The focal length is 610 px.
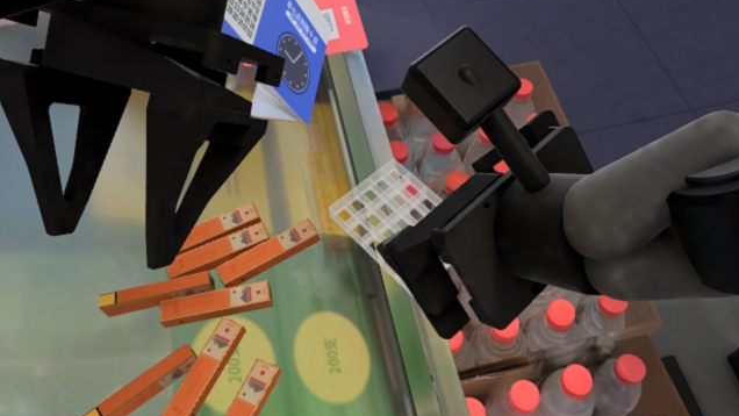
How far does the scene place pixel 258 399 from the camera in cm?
41.0

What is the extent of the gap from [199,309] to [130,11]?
26.4cm

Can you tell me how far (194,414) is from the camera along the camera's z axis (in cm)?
41.4

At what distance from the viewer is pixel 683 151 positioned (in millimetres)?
235

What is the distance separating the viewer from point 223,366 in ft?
1.415

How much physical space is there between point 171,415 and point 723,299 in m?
1.144

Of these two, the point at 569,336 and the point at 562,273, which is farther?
the point at 569,336

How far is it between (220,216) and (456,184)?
358mm

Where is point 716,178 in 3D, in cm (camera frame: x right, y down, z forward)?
(12.9, -1.1, 22.6)

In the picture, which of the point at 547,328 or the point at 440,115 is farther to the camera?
the point at 547,328

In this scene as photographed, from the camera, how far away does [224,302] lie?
448 mm

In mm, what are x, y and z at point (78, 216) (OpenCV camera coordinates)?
(-136, 4, 286)

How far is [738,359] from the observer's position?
109.8cm

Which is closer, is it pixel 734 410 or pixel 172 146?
pixel 172 146

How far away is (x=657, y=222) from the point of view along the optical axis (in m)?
0.250

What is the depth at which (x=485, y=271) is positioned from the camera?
0.311 meters

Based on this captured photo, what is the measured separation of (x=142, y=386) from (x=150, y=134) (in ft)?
0.804
